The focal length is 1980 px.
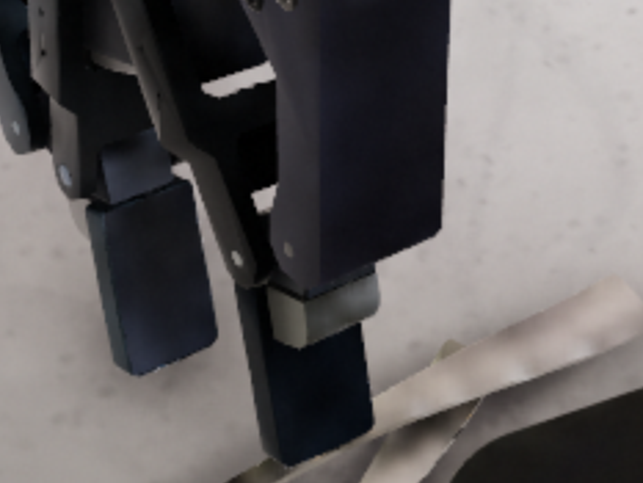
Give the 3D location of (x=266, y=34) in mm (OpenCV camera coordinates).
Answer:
(-9, -32, 309)

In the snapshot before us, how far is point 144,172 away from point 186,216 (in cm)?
1.4

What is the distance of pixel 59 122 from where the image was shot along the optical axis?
387mm

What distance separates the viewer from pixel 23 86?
40.1 cm

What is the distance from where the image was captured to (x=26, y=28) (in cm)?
40.5

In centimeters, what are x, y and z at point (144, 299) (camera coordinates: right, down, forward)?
(-3.6, 1.2, 40.3)

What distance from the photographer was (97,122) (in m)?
0.383

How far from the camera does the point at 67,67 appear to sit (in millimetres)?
370

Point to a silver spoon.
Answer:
[412,442]

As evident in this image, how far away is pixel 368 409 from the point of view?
0.370 m

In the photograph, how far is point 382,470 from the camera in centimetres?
41.1

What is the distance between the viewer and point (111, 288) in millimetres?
399
